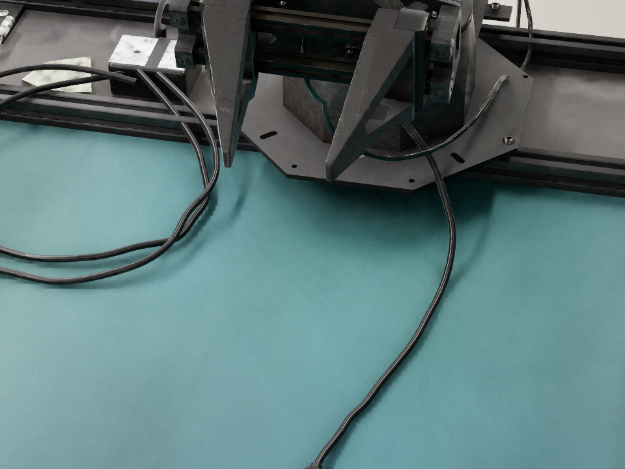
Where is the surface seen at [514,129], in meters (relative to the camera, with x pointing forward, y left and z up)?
(1.201, -0.137, 0.071)

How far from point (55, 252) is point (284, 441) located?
9.24 inches

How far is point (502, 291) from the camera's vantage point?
44.56 inches

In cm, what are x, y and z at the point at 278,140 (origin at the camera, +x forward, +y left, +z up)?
(119.5, 2.3, 6.4)

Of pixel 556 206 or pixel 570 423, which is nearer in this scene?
pixel 570 423

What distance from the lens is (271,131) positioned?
120.3 centimetres

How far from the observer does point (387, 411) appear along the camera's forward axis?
1048 mm

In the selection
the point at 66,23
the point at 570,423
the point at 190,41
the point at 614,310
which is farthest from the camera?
the point at 66,23

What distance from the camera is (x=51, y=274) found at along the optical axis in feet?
3.776

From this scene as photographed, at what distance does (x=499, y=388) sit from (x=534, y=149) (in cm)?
22.2

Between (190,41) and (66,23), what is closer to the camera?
(190,41)

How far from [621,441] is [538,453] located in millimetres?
50

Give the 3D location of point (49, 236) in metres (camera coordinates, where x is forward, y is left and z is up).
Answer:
(1.182, 0.176, -0.002)

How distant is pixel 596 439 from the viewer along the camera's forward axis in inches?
40.46

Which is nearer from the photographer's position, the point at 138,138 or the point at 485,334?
the point at 485,334

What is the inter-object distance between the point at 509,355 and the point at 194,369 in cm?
19.3

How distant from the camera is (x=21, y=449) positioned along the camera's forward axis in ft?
3.370

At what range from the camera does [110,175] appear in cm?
123.5

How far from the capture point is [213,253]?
116.6 cm

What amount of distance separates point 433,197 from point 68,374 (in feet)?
0.949

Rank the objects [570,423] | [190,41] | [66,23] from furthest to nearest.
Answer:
1. [66,23]
2. [570,423]
3. [190,41]

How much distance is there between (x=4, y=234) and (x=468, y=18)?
34.1 cm

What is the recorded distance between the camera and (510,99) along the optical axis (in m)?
1.229
